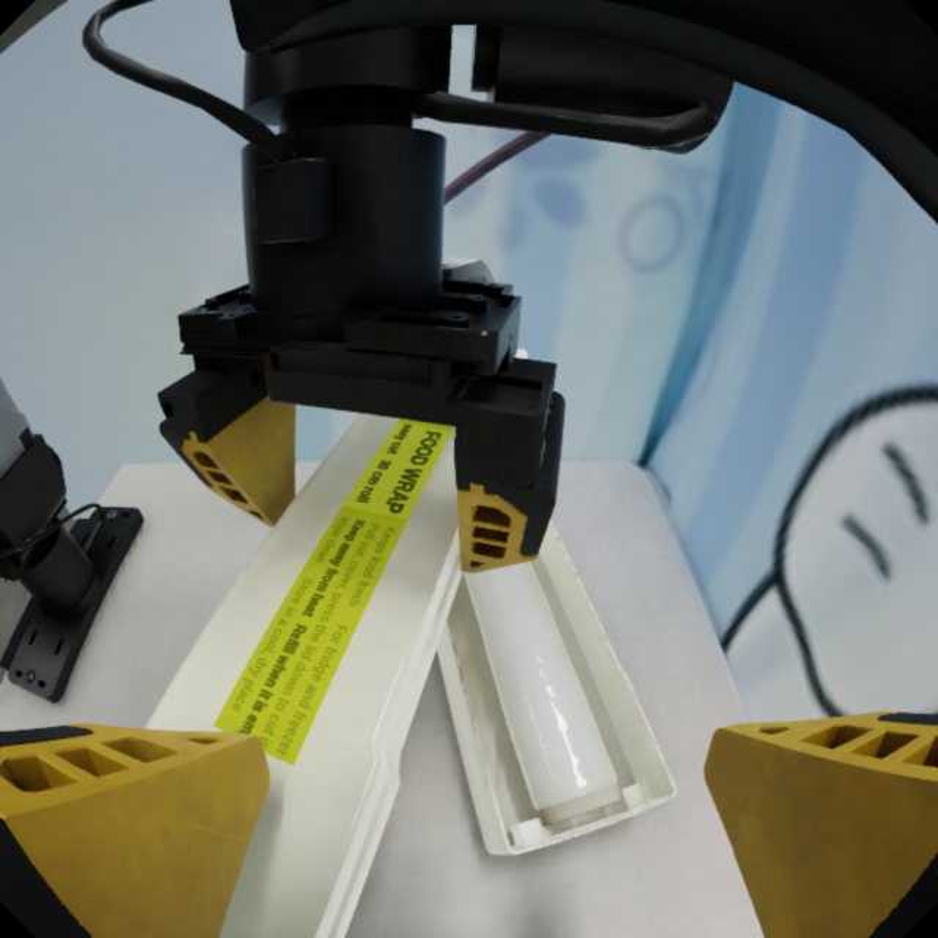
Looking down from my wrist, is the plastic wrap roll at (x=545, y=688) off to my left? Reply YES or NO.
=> NO
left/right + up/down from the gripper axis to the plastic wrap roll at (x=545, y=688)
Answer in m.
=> right: 0.033 m, then down: 0.049 m
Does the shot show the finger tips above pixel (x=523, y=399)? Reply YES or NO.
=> NO
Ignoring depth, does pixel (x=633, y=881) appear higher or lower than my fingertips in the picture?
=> lower
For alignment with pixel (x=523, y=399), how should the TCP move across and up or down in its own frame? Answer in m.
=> right: 0.009 m, then up: 0.075 m
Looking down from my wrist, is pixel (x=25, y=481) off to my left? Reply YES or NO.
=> YES
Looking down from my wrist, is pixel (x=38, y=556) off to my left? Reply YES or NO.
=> YES
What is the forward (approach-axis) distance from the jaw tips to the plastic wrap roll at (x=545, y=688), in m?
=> around 0.117 m
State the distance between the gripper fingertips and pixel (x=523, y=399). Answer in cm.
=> around 8.4 cm
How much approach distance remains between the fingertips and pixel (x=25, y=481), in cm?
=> around 10.9 cm
